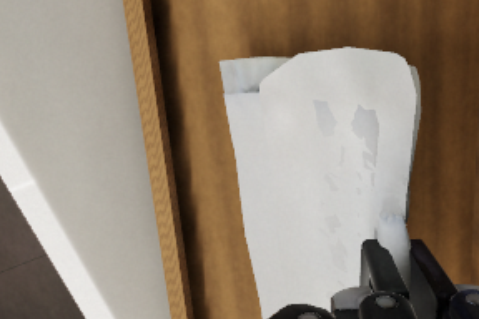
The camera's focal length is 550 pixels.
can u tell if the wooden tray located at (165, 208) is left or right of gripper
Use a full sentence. In this image, the wooden tray located at (165, 208) sits on the gripper's left.
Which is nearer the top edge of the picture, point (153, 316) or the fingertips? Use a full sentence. The fingertips are closer to the top edge than point (153, 316).
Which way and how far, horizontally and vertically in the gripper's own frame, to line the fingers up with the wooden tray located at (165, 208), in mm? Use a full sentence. To line the gripper up with the wooden tray located at (165, 208) in its own frame, it should move 87mm left and 14mm down.
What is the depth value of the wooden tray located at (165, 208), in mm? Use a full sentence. The distance from the camera to the wooden tray located at (165, 208) comes out to 264mm.
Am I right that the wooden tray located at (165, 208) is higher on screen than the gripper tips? Yes.
